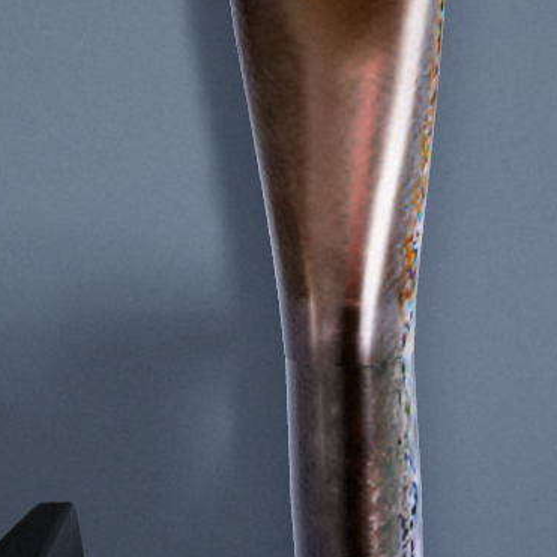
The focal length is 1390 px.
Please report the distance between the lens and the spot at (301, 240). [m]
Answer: About 0.147 m.
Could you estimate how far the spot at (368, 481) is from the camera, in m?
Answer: About 0.149 m.
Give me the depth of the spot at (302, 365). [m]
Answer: About 0.150 m.
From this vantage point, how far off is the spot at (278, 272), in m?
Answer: About 0.151 m.
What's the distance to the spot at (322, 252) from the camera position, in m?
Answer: About 0.146 m.
